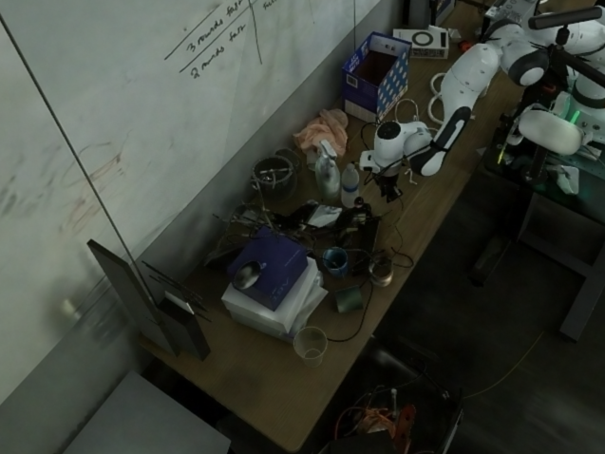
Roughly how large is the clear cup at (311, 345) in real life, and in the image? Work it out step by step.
True size ~ 10.2 cm
Edge pixels: (298, 332), (322, 356)
Size in the image = sqrt((322 - 298)**2 + (356 - 332)**2) = 34 px
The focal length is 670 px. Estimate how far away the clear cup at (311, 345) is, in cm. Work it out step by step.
Distance from the camera = focal length * true size / size in the image = 670 * 10.2 / 34 = 201.0 cm
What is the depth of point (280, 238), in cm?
195.6
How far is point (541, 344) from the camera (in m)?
2.611
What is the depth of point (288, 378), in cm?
195.8
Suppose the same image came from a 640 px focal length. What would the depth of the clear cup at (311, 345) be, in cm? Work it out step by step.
Distance from the camera = focal length * true size / size in the image = 640 * 10.2 / 34 = 192.0 cm
